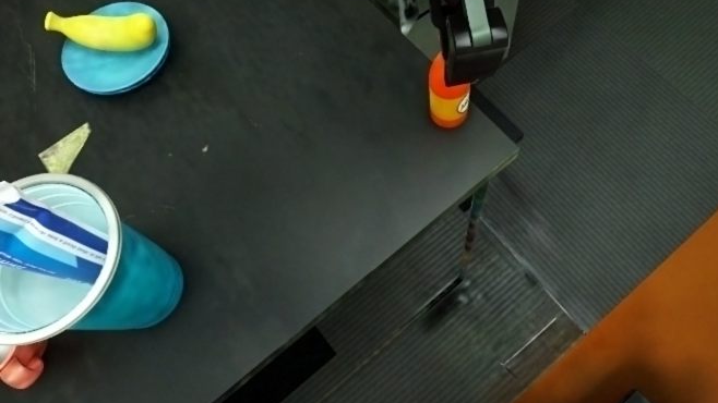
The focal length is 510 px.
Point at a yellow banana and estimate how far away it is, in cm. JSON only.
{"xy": [112, 39], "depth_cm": 45.3}
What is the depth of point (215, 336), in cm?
39.4
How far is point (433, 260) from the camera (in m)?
1.166
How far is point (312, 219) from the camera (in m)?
0.423
